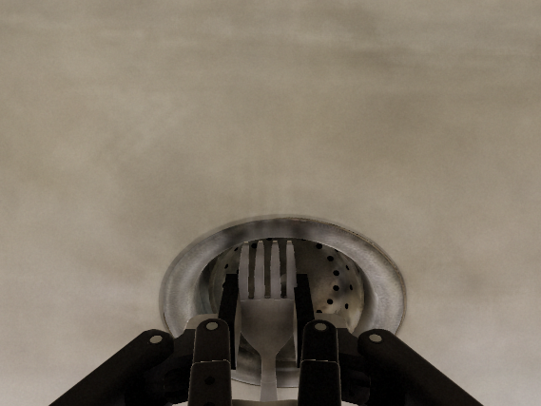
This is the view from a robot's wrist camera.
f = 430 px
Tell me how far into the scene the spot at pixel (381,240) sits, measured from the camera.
Somewhere near 17.8 cm.
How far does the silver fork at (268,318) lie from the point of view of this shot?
About 19.0 cm from the camera.
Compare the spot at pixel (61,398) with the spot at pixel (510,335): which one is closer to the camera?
It's the spot at pixel (61,398).
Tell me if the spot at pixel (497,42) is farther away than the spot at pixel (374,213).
No
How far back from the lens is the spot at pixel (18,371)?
22.5 cm.
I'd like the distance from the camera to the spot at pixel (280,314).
Looks like 18.9 cm.
